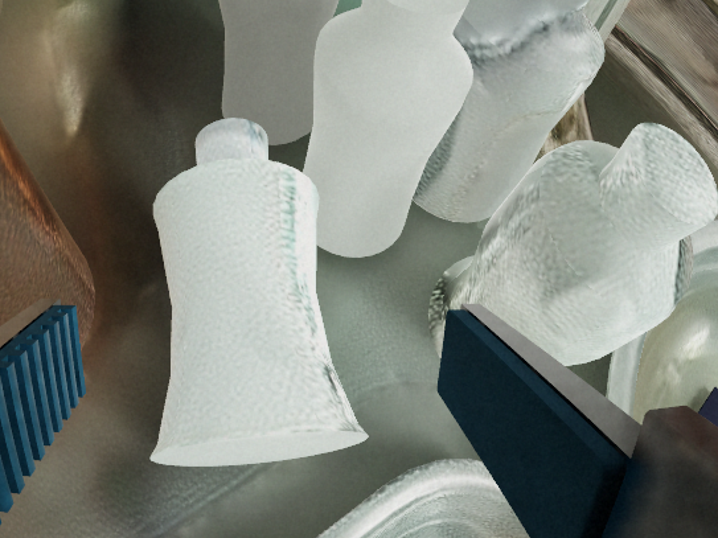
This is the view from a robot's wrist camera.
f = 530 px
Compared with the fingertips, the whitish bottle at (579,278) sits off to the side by 7.4 centimetres right.
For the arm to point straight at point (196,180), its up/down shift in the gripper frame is 2.4 centimetres up.
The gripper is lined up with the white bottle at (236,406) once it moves 0.7 centimetres left and 2.5 centimetres down.
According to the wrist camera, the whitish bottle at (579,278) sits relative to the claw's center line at 0.6 centimetres up.
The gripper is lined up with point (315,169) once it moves 1.7 centimetres right and 2.6 centimetres up.
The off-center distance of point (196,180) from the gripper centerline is 1.9 centimetres left.
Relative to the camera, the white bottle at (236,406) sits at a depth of 12.1 centimetres.
